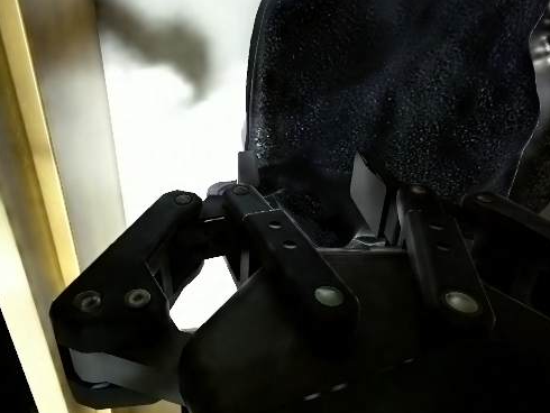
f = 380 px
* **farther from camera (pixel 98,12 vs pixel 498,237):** pixel 98,12
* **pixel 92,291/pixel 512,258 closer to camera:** pixel 92,291
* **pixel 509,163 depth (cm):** 31.2
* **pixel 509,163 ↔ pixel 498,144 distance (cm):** 2.7
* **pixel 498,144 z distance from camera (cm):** 29.5
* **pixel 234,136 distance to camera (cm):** 35.4
